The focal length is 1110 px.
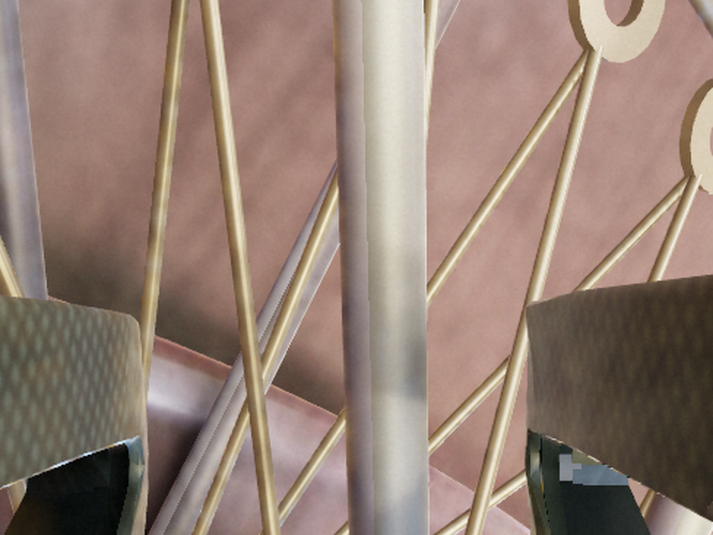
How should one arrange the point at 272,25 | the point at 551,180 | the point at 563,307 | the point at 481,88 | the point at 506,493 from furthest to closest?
1. the point at 551,180
2. the point at 481,88
3. the point at 272,25
4. the point at 506,493
5. the point at 563,307

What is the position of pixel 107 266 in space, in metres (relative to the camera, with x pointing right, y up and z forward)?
(-0.048, 0.000, 0.213)

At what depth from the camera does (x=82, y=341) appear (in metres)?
0.06

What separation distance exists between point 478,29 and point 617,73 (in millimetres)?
53

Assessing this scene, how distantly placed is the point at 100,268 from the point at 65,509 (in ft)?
0.46

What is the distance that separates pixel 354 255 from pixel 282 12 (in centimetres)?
15.5

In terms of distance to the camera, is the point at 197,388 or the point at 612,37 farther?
the point at 197,388

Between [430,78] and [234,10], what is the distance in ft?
0.35

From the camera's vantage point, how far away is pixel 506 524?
0.773ft

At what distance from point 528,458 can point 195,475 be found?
9.8cm

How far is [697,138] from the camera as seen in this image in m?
0.16

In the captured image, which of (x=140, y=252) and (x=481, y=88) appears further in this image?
(x=481, y=88)

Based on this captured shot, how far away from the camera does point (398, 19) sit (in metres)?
0.08

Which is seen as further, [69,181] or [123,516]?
[69,181]

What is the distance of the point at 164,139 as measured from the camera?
115 millimetres

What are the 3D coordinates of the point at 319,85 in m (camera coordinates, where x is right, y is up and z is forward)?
(-0.008, 0.038, 0.236)

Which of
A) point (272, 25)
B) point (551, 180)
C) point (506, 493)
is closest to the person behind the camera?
point (506, 493)

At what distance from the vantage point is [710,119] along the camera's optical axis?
161 millimetres

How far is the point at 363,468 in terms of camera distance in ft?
0.28

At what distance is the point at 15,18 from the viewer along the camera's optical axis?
138mm

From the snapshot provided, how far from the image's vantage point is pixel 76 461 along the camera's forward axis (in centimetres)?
7.9

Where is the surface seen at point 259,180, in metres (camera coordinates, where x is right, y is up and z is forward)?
(-0.020, 0.018, 0.231)

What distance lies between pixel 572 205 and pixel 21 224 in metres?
0.18
